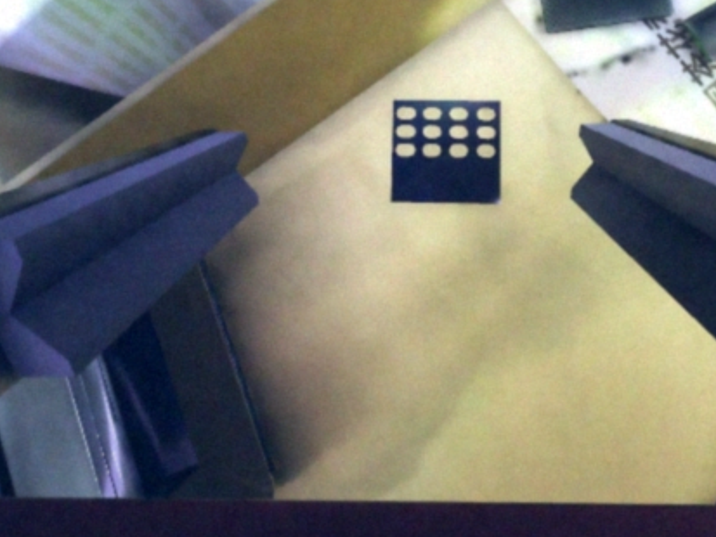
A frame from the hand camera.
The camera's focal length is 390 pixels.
What's the distance to the spot at pixel x=97, y=35 from the camera position? Answer in a sentence. That's 10.6 centimeters.
What's the distance to the spot at pixel x=11, y=168 from the camera position? Answer in a sentence. That's 10.0 centimeters.
What's the distance to the spot at pixel x=425, y=435 from the camera position? Answer in a sentence. That's 16.9 centimeters.
What's the distance to the spot at pixel x=560, y=399 from the camera position? Answer in a sentence. That's 15.9 centimeters.
What's the distance to the spot at pixel x=486, y=33 from the camera position? Answer in a sentence. That's 15.4 centimeters.
